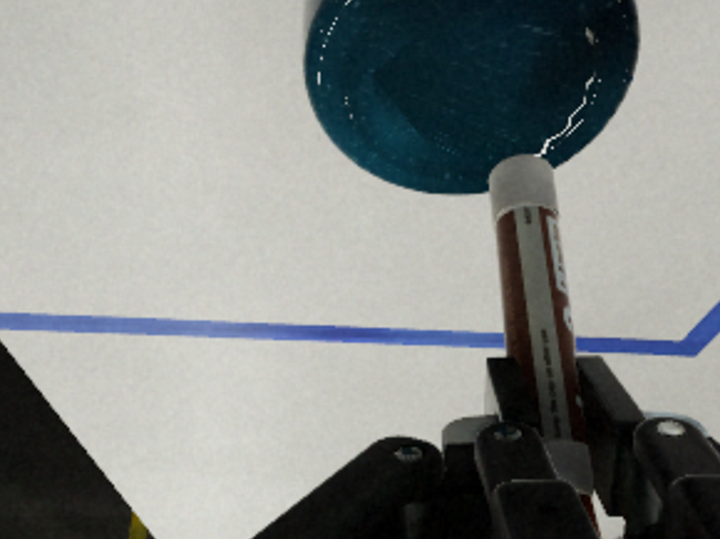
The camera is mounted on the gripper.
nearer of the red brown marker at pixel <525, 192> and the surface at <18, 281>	red brown marker at pixel <525, 192>
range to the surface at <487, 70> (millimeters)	208
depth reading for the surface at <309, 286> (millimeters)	461
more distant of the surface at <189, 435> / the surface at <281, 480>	surface at <281, 480>
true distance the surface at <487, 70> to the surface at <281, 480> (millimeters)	658
